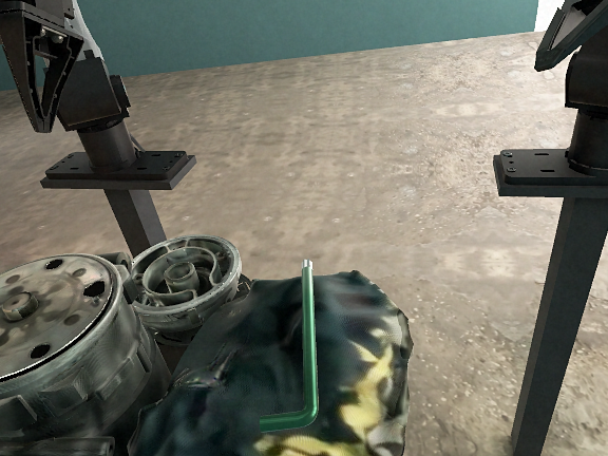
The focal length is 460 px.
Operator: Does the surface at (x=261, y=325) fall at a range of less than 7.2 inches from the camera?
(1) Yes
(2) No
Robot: (2) No
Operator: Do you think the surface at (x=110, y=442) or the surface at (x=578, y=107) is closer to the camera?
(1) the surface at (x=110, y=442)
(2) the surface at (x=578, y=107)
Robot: (1) the surface at (x=110, y=442)
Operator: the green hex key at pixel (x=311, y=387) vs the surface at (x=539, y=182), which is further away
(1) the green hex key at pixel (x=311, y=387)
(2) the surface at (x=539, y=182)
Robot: (2) the surface at (x=539, y=182)
